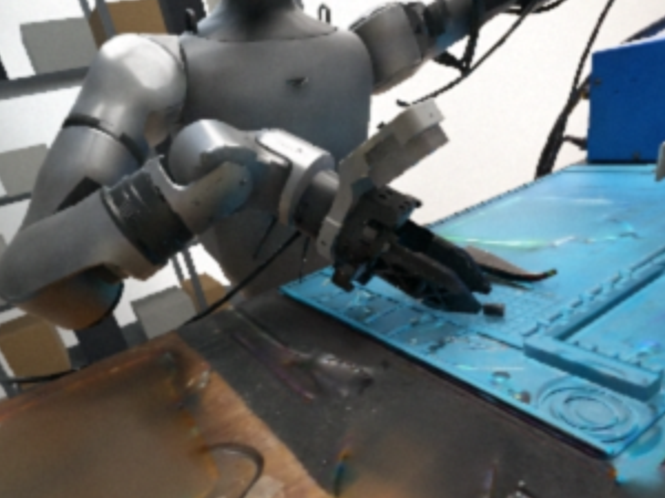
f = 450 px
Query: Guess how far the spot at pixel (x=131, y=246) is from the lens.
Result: 11.2 in
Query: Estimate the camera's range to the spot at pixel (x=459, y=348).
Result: 10.7 in
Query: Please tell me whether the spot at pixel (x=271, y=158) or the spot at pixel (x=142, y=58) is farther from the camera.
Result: the spot at pixel (x=142, y=58)
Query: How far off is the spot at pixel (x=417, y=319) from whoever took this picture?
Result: 12.3 in
